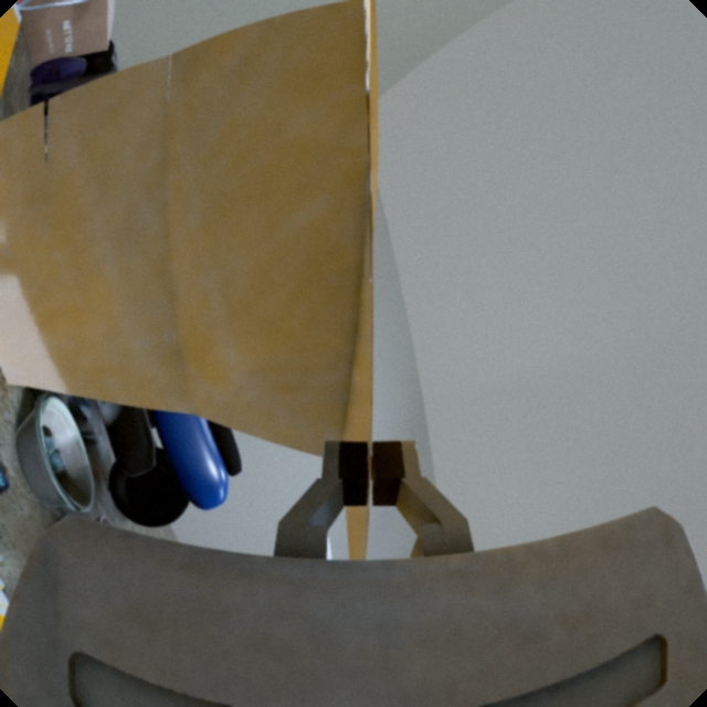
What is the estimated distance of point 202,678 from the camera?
0.040 meters

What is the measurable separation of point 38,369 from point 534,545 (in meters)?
0.590

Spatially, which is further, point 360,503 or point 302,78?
point 302,78

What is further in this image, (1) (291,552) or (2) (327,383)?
(2) (327,383)

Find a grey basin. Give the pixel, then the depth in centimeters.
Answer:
(76,494), 80.1 centimeters

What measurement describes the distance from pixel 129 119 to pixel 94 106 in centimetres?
5.8

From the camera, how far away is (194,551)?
0.066m

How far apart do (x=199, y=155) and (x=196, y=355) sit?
0.661 ft

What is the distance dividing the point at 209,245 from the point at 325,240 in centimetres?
11.4

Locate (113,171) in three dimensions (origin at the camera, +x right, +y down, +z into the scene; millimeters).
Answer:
(-241, -183, 242)

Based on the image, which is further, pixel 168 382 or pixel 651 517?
pixel 168 382

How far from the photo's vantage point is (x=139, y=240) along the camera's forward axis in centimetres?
27.8

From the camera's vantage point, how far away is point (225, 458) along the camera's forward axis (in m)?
1.554

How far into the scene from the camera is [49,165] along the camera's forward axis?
224mm

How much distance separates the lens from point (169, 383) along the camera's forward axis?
0.358 m

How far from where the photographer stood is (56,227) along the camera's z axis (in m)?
0.262

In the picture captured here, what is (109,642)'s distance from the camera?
1.62 inches

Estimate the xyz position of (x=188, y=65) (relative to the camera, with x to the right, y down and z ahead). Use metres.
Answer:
(-0.140, -0.245, 0.186)
